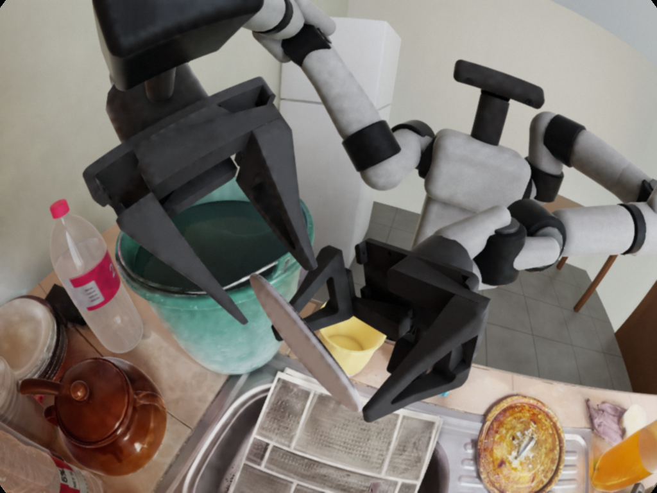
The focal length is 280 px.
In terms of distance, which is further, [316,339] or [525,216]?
[525,216]

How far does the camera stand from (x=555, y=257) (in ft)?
0.66

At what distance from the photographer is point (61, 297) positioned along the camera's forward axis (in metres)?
0.47

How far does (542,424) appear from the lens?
374 millimetres

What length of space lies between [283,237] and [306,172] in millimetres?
1667

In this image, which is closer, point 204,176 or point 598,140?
point 204,176

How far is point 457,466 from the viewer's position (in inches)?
13.69

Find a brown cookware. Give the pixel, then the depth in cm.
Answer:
[95, 395], 25.4 cm

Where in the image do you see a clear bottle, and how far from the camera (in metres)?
[76, 265], 0.302 metres

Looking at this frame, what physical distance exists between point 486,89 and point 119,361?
0.79 m

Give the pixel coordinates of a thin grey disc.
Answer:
(301, 345)

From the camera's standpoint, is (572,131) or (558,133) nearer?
(572,131)

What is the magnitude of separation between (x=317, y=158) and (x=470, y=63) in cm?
135.3

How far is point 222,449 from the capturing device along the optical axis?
375 mm

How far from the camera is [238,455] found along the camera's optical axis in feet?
1.40

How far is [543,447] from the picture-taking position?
0.34m

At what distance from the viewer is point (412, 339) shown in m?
0.25

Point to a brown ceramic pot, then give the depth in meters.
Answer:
(145, 419), 0.285 meters

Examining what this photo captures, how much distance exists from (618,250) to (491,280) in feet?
0.63

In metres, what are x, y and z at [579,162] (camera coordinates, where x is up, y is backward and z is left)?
(0.145, -0.330, -0.435)

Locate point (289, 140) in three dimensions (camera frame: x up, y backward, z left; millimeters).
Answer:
(50, -126, 19)
